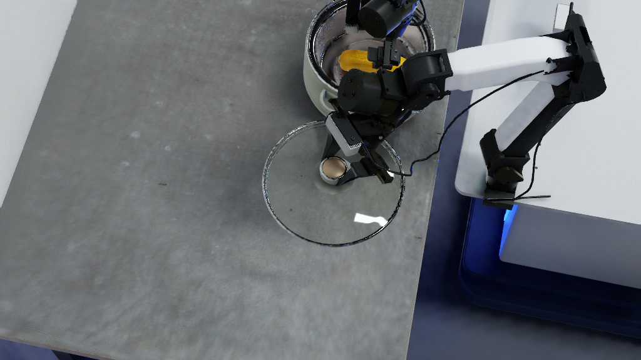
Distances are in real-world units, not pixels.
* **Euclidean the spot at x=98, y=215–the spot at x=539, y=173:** 3 feet
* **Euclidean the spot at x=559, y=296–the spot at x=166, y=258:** 3 feet
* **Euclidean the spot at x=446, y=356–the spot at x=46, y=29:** 4 feet
